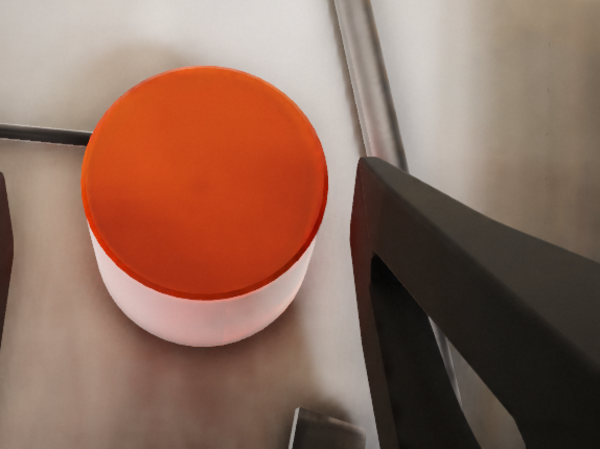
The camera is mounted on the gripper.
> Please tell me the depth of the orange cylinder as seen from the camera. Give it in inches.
4.4 inches
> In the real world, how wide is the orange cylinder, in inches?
1.3 inches
